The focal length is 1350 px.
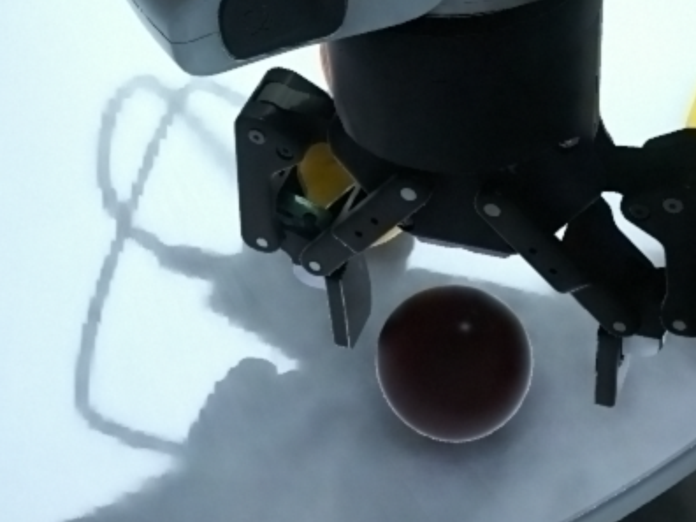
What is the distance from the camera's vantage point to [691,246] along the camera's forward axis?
37.8 cm

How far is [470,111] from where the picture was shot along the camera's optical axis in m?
0.34

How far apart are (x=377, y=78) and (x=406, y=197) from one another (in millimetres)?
60

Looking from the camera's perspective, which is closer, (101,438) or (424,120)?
(424,120)

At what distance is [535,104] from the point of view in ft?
1.15

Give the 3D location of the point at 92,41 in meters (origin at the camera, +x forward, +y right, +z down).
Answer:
(0.662, -0.126, -0.108)

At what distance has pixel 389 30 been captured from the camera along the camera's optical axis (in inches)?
13.14

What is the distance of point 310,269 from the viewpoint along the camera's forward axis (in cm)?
44.6

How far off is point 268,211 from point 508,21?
5.07 inches

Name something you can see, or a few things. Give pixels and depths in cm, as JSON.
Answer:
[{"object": "dark plum", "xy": [473, 362], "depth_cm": 43.8}]

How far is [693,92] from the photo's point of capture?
0.60 metres

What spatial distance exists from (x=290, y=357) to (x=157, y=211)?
0.10 metres

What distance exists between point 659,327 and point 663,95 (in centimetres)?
21.2

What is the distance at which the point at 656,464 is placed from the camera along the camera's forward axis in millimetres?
459

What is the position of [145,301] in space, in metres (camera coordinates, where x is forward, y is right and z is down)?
(0.532, -0.081, 0.016)

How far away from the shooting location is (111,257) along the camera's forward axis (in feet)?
1.81

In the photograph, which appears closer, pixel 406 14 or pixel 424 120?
pixel 406 14

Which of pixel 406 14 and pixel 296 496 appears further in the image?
pixel 296 496
